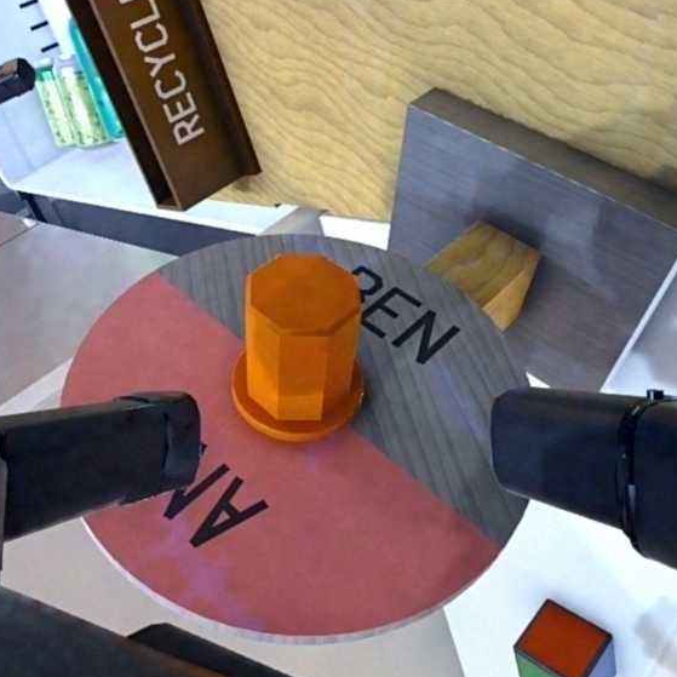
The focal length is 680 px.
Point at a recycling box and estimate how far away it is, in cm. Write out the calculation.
Position in the image: (185, 89)
Edges: (96, 72), (208, 22)
Span in the image = sqrt((208 - 96)**2 + (72 - 22)**2) = 123 px
Real span ~ 5.7 cm
Depth = focal length * real span / span in the image = 680 * 5.7 / 123 = 31.5 cm
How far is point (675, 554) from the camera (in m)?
0.086
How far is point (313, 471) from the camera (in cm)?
15.1
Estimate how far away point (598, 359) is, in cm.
22.9
